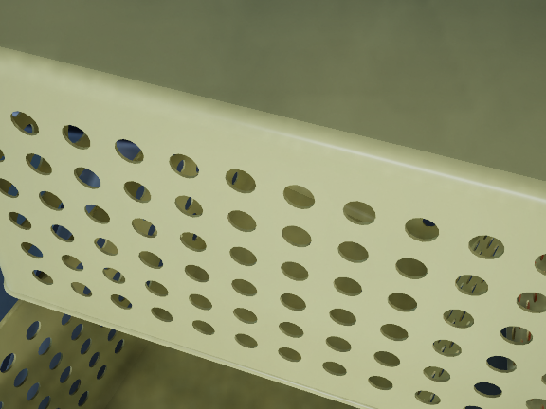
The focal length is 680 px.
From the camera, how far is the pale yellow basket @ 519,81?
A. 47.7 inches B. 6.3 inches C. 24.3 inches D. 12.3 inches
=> B
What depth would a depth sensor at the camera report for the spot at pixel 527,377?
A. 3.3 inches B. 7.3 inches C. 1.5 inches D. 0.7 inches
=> B
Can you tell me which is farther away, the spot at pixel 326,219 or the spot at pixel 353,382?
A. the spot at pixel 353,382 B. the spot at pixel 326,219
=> A
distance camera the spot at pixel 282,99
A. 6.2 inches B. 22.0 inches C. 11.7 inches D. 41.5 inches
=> A
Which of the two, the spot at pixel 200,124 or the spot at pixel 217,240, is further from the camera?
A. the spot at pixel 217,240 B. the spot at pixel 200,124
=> A
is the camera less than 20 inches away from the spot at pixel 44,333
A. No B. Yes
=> B
